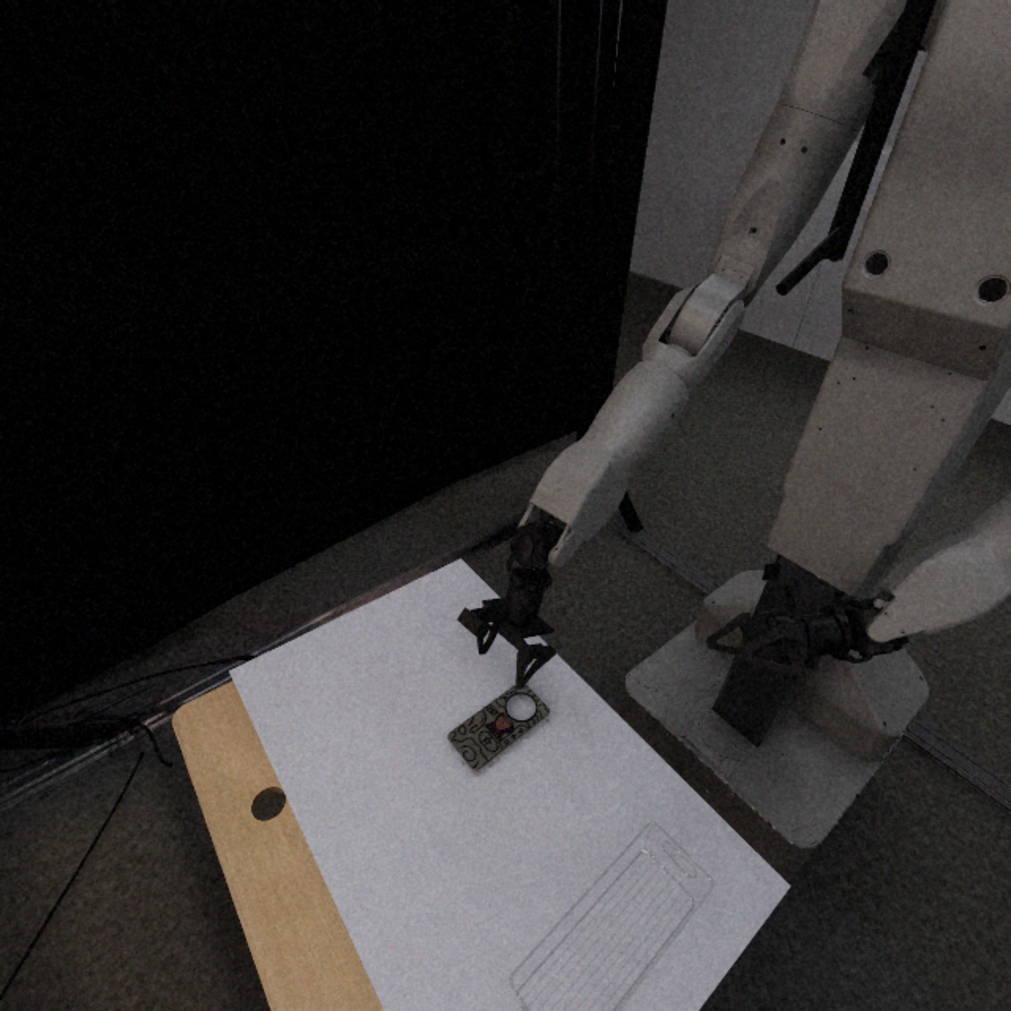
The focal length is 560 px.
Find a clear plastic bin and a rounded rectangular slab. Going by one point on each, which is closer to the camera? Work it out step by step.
Clear plastic bin: pixel (650, 909), depth ≈ 72.9 cm
Rounded rectangular slab: pixel (485, 730), depth ≈ 91.1 cm
Compare the depths: 72.9 < 91.1
Closer: clear plastic bin
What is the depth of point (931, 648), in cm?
177.9
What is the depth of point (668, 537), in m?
2.180
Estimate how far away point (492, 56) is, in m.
1.610
